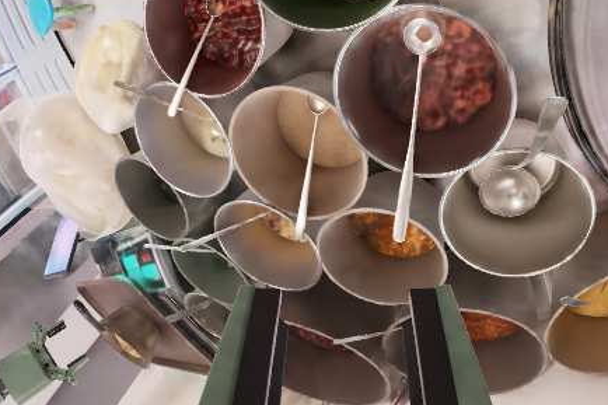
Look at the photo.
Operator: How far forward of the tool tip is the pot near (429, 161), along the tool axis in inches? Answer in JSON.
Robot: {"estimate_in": 7.6}
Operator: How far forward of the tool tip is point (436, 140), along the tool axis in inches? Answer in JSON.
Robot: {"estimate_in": 8.7}
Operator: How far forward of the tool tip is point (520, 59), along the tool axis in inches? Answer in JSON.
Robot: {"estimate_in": 9.7}
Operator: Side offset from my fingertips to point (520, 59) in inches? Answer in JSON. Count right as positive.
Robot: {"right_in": 6.3}
